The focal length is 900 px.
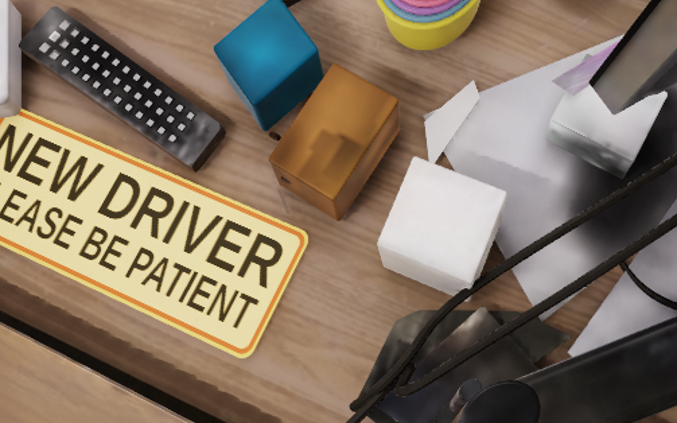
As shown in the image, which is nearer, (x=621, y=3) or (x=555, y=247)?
(x=555, y=247)

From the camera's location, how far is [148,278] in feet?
2.128

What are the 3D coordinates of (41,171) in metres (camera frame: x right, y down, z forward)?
(-0.226, -0.030, 0.681)

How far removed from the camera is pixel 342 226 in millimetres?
651

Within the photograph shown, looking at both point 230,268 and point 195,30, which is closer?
point 230,268

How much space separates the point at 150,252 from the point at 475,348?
0.828 feet

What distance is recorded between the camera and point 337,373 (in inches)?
24.38

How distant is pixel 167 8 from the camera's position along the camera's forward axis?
718 millimetres

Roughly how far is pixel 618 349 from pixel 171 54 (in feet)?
1.319

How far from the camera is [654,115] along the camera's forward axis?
612 millimetres

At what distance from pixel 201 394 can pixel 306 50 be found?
0.824 ft

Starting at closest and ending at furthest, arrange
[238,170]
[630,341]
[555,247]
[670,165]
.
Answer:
[630,341] < [670,165] < [555,247] < [238,170]

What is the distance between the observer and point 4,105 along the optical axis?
2.222 ft

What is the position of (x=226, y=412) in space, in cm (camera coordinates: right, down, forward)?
(-7.7, 13.8, 61.8)

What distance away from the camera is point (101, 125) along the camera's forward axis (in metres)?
0.691

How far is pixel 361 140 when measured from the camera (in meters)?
0.613

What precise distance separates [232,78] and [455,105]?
16.5cm
